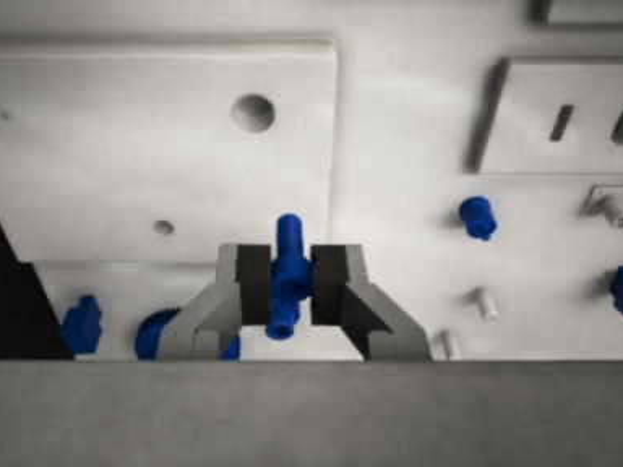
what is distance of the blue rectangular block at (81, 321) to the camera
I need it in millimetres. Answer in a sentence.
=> The distance from the camera to the blue rectangular block at (81, 321) is 274 mm.
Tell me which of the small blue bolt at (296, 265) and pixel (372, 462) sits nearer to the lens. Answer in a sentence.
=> For the small blue bolt at (296, 265) versus pixel (372, 462), closer to the camera is pixel (372, 462).
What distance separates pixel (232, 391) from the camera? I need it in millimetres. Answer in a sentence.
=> In camera coordinates, pixel (232, 391) has a depth of 103 mm.
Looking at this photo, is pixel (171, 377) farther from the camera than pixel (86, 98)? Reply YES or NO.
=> NO
